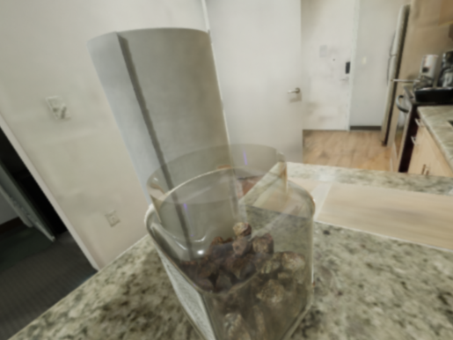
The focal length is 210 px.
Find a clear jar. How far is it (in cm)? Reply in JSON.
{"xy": [239, 254], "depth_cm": 11.9}
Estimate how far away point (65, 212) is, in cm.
120.6
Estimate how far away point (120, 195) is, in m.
1.461
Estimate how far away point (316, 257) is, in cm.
27.9
